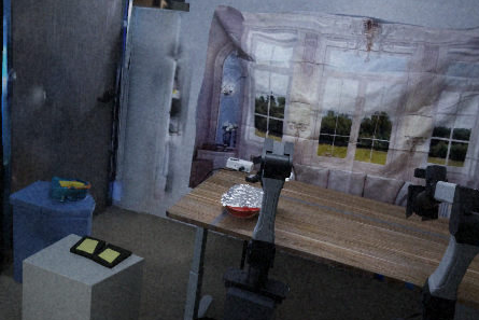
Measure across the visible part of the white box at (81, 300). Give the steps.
Actual span ≈ 54.2 cm
Edge pixels: (22, 295), (139, 306)
Span in the image = √((139 - 22)² + (306 - 295)²) = 118 px
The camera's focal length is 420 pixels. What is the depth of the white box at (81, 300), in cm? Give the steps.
Depth = focal length × actual span / span in the image = 420 × 54.2 / 118 = 192.9 cm
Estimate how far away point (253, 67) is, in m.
2.149
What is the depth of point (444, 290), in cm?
109.2
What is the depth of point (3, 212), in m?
2.394
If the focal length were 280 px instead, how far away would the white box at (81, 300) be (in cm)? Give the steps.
Depth = focal length × actual span / span in the image = 280 × 54.2 / 118 = 128.6 cm
